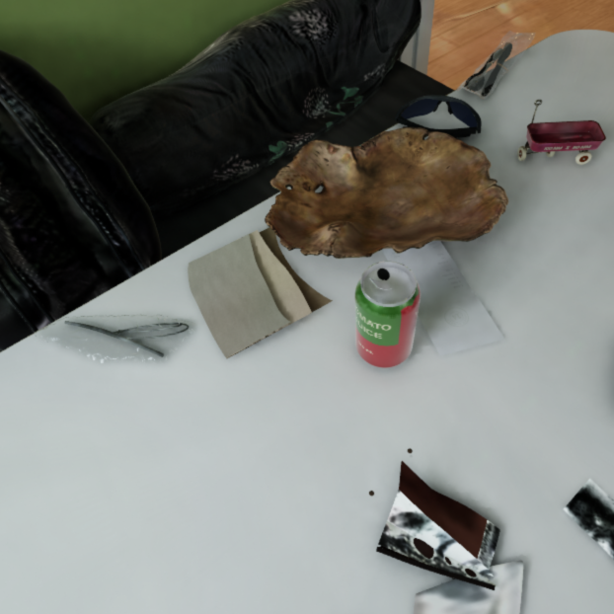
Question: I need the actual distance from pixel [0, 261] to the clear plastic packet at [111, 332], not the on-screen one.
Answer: 24.0 cm

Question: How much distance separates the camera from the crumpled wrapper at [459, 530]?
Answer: 46.0 cm

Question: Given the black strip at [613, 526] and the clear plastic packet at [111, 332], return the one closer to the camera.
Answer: The black strip

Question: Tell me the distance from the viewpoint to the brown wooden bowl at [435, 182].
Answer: 72.1 cm

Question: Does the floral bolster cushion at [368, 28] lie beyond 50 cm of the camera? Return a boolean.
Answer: True

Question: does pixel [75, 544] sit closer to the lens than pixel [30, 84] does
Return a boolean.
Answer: True

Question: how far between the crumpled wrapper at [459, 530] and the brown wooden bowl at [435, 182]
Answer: 46.5 cm

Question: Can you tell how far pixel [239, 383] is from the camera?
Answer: 58.4 cm

